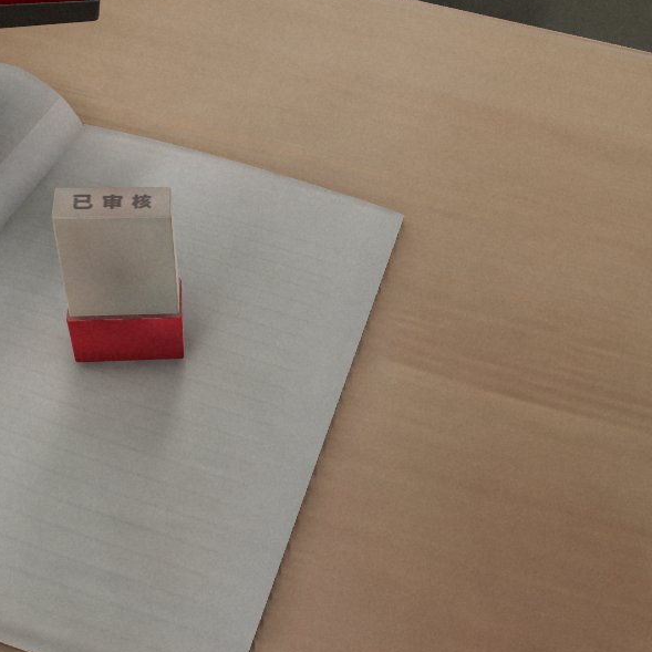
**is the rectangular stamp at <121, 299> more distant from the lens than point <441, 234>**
no

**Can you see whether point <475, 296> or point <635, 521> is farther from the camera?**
point <475, 296>

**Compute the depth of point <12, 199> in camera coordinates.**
33.7 centimetres

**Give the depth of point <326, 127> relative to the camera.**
39.7 centimetres

